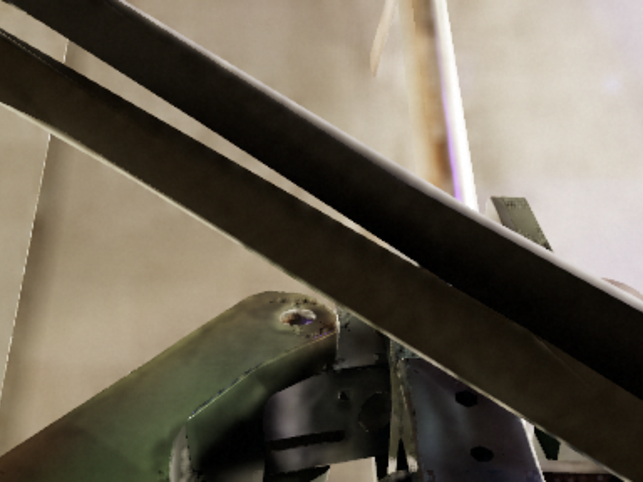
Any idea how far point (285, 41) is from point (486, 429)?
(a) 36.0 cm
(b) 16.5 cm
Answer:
(b)
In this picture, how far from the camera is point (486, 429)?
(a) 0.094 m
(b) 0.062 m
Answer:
(a)
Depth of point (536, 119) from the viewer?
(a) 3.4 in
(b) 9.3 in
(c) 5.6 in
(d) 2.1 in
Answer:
(b)
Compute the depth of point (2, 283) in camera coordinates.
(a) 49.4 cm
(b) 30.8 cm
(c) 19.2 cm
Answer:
(b)
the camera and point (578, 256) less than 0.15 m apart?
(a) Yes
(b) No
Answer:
(b)
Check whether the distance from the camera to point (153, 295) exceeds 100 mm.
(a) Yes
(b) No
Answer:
(a)
